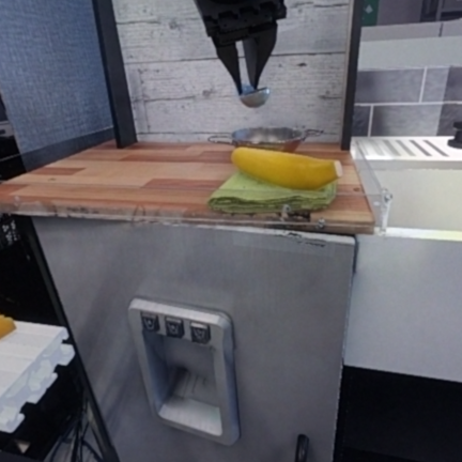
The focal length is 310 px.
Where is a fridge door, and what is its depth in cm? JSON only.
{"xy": [214, 325], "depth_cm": 28.0}
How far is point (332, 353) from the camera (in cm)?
26.6
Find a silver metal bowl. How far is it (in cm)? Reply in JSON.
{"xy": [283, 136], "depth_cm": 42.2}
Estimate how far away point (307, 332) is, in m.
0.265
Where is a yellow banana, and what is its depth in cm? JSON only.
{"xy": [294, 174], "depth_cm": 25.4}
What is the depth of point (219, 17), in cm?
28.9
